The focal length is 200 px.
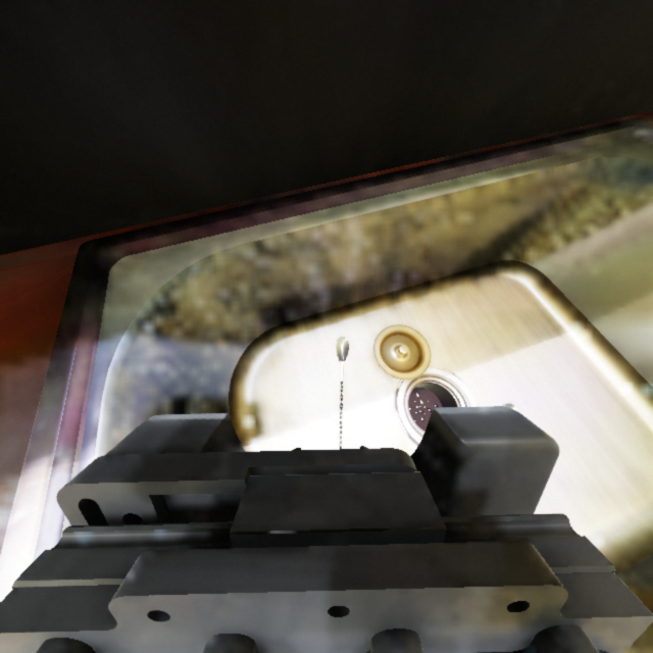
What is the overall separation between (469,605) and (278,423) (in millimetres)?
275

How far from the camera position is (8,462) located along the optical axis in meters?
0.107

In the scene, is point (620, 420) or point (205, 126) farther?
point (620, 420)

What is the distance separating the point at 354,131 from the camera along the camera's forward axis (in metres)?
0.172

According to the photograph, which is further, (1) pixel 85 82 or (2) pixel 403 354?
(2) pixel 403 354

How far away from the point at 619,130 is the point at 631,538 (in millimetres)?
433

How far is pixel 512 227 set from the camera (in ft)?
0.882

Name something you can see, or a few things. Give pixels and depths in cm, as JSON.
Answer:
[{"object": "silver bar spoon", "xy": [342, 346], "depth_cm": 30.6}, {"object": "drain stopper", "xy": [398, 355], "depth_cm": 29.5}]

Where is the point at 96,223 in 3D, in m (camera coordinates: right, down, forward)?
(-0.198, -0.088, 0.173)

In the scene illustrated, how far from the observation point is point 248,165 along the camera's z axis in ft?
0.559

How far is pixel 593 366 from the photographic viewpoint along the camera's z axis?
0.287m

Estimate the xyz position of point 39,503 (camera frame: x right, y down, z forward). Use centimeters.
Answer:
(-13.8, 8.5, 9.7)

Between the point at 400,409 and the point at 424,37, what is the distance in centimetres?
33.9

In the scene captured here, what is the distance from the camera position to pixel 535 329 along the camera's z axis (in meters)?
0.313

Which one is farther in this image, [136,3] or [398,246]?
[398,246]

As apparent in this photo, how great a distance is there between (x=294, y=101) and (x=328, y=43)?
0.113 feet

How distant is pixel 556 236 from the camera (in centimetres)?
28.8

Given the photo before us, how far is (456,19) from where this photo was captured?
5.33 inches
